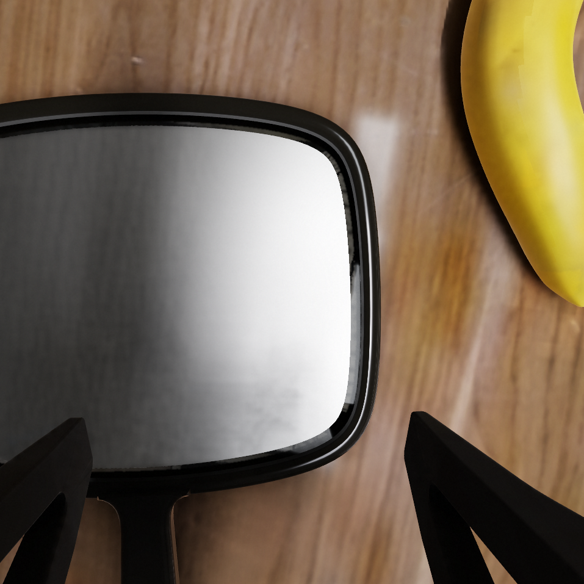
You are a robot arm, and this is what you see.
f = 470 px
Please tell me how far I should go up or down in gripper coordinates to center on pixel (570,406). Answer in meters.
The gripper should go 0.057 m down.

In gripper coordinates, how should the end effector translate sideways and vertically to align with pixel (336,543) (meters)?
Go 0.034 m to the right and 0.108 m down.

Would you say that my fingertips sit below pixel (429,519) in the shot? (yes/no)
No.

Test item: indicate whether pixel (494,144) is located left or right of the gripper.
I'm going with right.

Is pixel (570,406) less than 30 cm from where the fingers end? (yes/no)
yes

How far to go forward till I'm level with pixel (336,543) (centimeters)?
About 4.6 cm, forward only.

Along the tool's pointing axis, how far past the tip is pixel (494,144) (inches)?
3.3 in in the pointing direction.

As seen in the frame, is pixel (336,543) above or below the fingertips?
In the frame, pixel (336,543) is below the fingertips.

